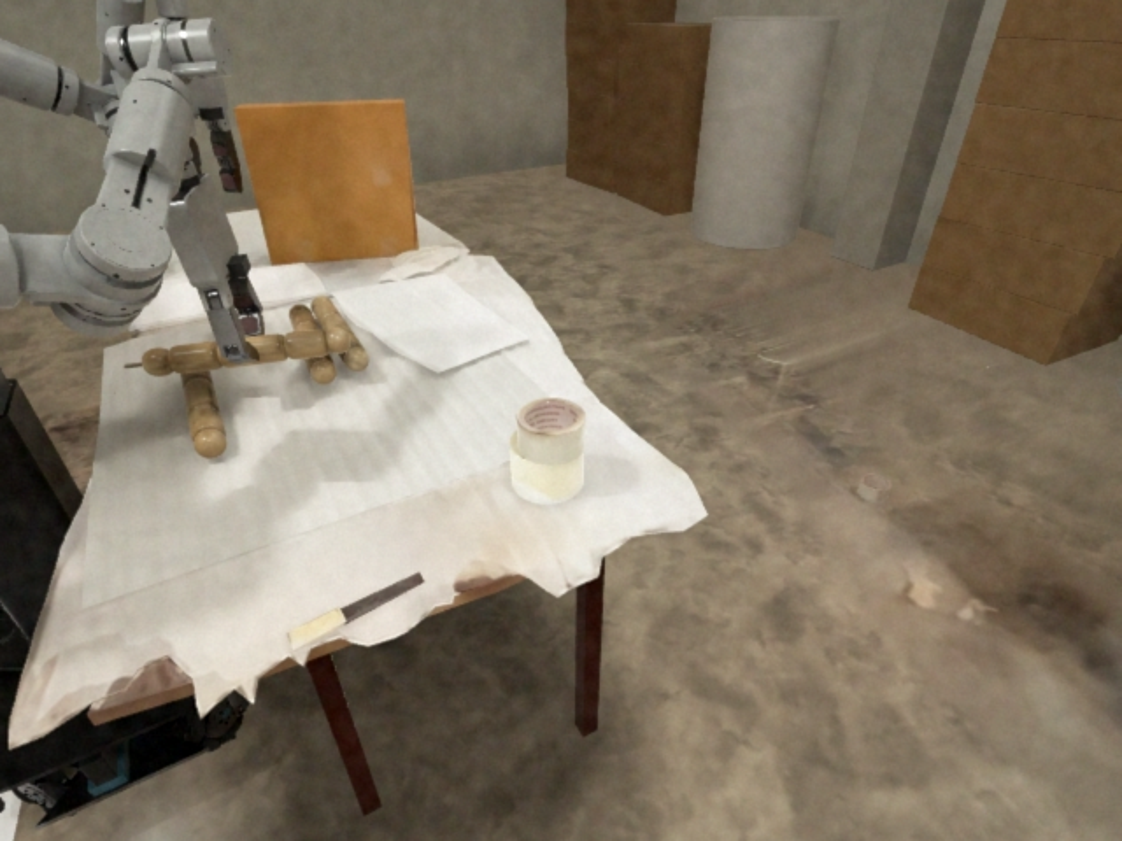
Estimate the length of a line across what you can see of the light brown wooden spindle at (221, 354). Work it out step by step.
Actual size: about 36.2 cm
Edges: (124, 366), (350, 339)
Size in pixels = sqrt((350 - 124)^2 + (366 - 339)^2) = 228 px
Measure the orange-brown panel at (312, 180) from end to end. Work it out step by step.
Actual size: about 39.1 cm
Edges: (252, 187), (411, 171)
Size in pixels = sqrt((411 - 252)^2 + (187 - 171)^2) = 160 px
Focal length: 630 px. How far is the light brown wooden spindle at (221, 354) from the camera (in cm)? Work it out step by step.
Distance = focal length * actual size / size in pixels = 630 * 36.2 / 228 = 100.0 cm
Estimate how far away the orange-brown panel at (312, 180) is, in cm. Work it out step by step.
Distance = focal length * actual size / size in pixels = 630 * 39.1 / 160 = 154.0 cm
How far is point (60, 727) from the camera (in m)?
1.065
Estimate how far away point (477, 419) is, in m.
1.050
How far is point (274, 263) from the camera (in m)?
1.671
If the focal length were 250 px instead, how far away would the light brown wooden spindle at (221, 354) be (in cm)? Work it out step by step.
Distance = focal length * actual size / size in pixels = 250 * 36.2 / 228 = 39.7 cm
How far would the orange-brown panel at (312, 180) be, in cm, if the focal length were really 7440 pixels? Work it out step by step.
Distance = focal length * actual size / size in pixels = 7440 * 39.1 / 160 = 1818.2 cm
